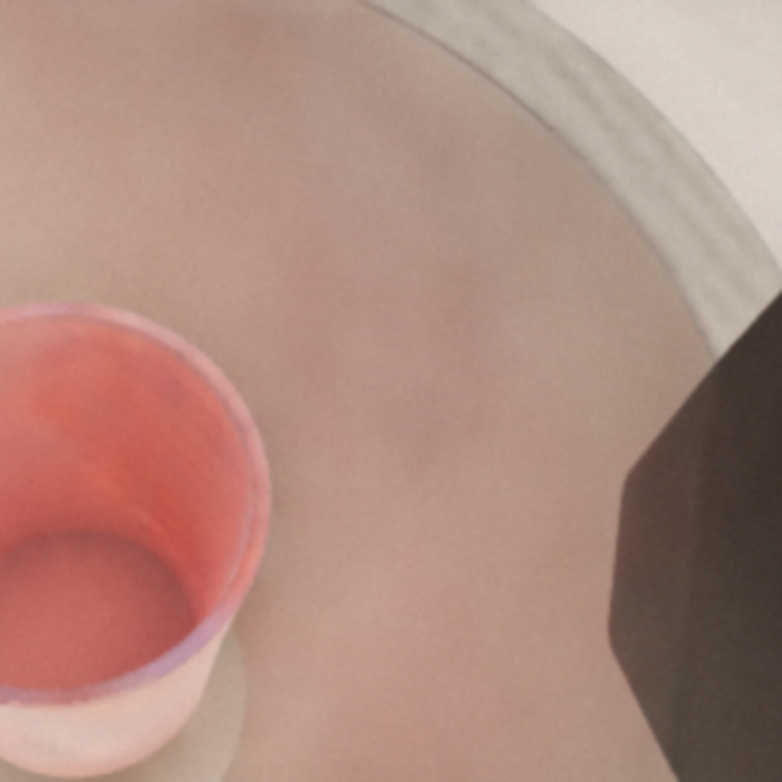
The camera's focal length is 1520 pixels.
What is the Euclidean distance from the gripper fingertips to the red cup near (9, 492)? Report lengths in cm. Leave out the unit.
9.2
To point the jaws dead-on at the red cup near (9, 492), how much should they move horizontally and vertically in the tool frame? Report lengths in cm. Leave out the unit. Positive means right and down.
(-2.0, 3.3)
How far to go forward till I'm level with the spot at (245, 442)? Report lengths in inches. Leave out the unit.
2.1
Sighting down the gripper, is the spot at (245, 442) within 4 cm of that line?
Yep.
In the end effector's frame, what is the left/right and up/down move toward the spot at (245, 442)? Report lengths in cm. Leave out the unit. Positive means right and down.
(0.8, 1.4)
